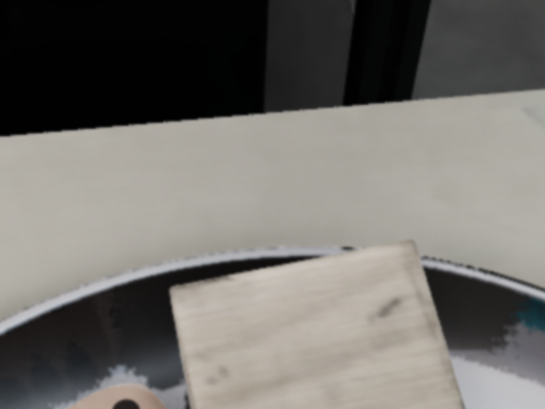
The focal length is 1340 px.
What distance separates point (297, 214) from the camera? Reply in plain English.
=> In camera coordinates, point (297, 214) has a depth of 32.4 cm.
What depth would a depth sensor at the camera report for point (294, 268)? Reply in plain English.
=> Point (294, 268) lies at roughly 25.4 cm from the camera.
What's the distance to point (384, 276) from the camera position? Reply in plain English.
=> Along the camera's viewing axis, point (384, 276) is 25.3 cm out.
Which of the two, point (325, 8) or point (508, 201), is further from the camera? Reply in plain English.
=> When point (325, 8) and point (508, 201) are compared by camera distance, the farther is point (325, 8).
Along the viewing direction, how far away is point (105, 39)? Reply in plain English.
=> The image puts point (105, 39) at a depth of 68.8 cm.
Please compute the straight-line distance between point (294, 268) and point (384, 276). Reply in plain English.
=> The direct distance between point (294, 268) and point (384, 276) works out to 1.7 cm.
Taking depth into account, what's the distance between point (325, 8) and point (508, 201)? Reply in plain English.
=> The real-world distance between point (325, 8) and point (508, 201) is approximately 70.3 cm.
